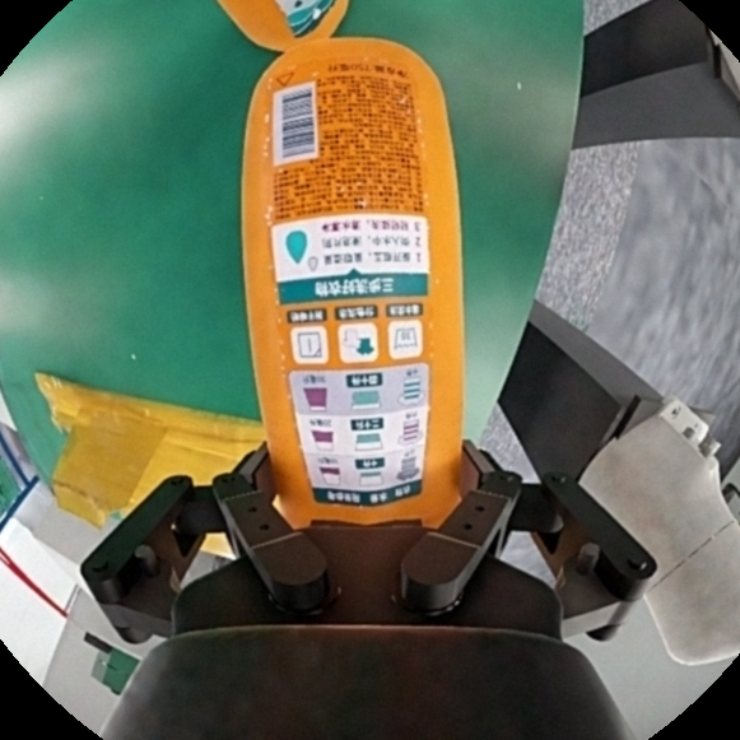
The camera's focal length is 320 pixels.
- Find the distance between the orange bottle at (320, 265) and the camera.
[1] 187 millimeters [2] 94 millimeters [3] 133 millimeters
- 2
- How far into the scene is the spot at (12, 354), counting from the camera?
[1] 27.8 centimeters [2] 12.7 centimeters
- 1
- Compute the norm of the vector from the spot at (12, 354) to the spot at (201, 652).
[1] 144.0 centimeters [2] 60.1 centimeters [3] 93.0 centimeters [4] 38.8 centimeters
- 2
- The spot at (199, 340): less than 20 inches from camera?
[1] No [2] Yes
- 2
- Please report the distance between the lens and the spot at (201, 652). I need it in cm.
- 2.0 centimeters
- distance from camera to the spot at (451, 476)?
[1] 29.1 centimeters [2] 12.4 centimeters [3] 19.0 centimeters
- 2
